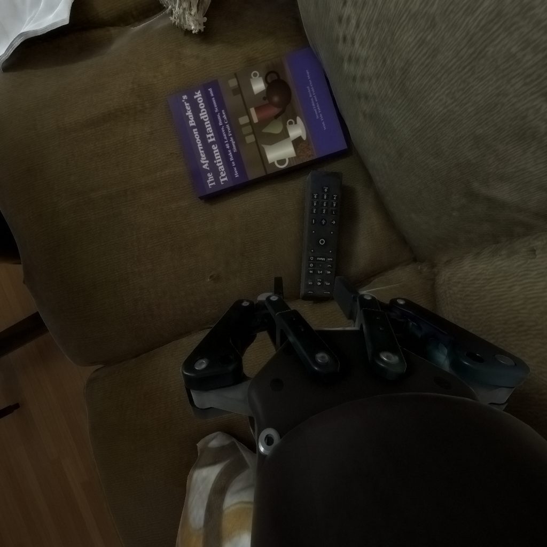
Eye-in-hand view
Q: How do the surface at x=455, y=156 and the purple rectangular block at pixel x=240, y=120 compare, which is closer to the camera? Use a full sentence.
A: When the surface at x=455, y=156 and the purple rectangular block at pixel x=240, y=120 are compared by distance to the camera, the closer is the surface at x=455, y=156.
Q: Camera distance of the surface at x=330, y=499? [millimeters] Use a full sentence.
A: The camera sees the surface at x=330, y=499 at a depth of 29 millimeters.
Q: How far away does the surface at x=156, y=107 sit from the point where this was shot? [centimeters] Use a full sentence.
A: The surface at x=156, y=107 is at a depth of 27.7 centimeters.
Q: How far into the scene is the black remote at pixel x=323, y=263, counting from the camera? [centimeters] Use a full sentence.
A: The estimated depth of the black remote at pixel x=323, y=263 from the camera is 25.4 centimeters.
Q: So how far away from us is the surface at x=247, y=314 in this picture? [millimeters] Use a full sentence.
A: Looking through the camera, the surface at x=247, y=314 is about 108 millimeters away.
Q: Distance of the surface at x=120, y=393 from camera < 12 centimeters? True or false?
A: false
